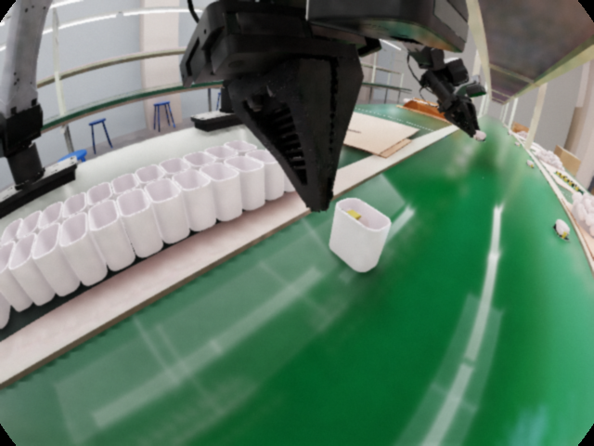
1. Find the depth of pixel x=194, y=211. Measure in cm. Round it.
Depth: 20 centimeters.
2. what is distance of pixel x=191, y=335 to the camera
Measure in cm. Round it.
Close to 13 centimeters.
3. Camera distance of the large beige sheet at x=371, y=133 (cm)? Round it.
Somewhere near 52 centimeters.
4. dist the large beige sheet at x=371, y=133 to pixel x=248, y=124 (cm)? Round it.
~46 centimeters
